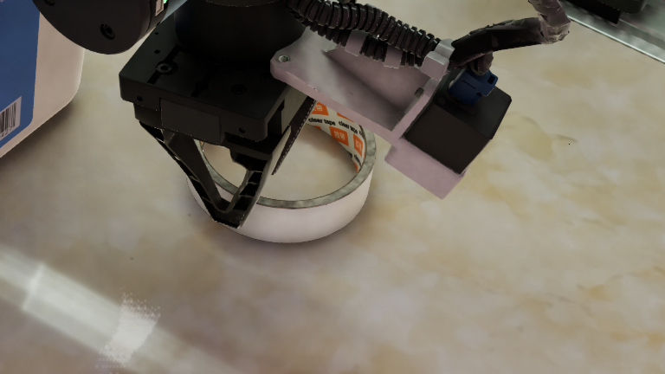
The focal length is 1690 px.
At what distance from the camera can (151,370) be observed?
2.388ft

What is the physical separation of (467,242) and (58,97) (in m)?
0.207

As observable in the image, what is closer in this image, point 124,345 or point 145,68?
point 145,68

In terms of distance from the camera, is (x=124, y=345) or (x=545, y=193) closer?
(x=124, y=345)

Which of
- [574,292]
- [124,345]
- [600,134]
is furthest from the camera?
[600,134]

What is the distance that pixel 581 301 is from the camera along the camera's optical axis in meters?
0.788

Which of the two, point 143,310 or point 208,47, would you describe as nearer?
point 208,47

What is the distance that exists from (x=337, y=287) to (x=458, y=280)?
0.058 m

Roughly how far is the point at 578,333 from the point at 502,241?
0.061m

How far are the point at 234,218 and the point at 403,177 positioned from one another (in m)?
0.110

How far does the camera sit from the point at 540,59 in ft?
2.962

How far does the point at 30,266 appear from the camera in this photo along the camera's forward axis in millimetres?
758

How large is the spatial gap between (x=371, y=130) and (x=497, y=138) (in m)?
0.185

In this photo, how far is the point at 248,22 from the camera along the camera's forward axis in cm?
66.5

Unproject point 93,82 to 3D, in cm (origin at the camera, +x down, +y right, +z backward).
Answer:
(-5.2, -12.0, -84.5)

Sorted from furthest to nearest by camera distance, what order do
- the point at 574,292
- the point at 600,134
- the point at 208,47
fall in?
the point at 600,134
the point at 574,292
the point at 208,47

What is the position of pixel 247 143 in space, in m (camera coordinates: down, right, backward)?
(-0.018, -0.035, -0.688)

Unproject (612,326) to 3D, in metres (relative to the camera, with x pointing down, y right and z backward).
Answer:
(0.065, 0.129, -0.780)

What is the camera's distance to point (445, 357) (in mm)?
754

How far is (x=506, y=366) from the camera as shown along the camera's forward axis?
75.5cm

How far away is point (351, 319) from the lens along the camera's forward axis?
2.500ft

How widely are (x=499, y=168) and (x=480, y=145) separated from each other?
0.573 ft

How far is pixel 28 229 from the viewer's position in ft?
2.536
